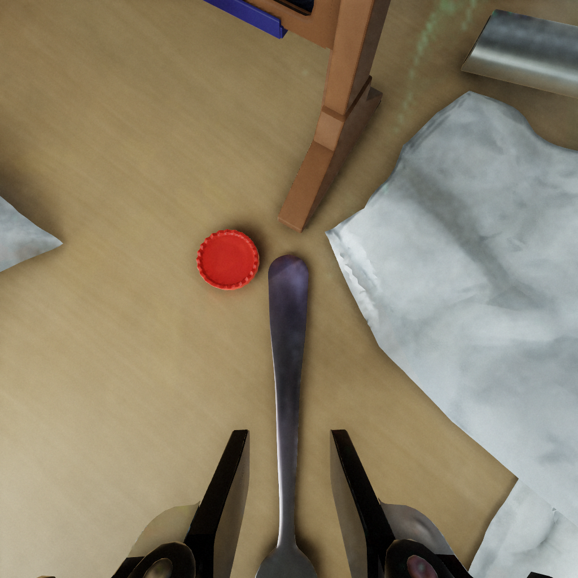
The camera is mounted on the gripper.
Q1. What's the camera's distance to the red disc seen at (240, 262)? I need it in metres. Return JSON.
A1. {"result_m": 0.104}

Q2. what is distance between the surface at (301, 223) and the surface at (3, 425)
I need it in metres. Return JSON.
A2. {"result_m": 0.183}

Q3. Compare the depth of the brown game rack seen at (344, 89) and the surface at (566, 314). Which is farther? Return JSON.
A3. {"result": "surface at (566, 314)"}

Q4. How far are the red disc seen at (240, 262) and the brown game rack seen at (344, 89) from each other? I need it in metres. Return JSON.
A4. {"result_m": 0.082}

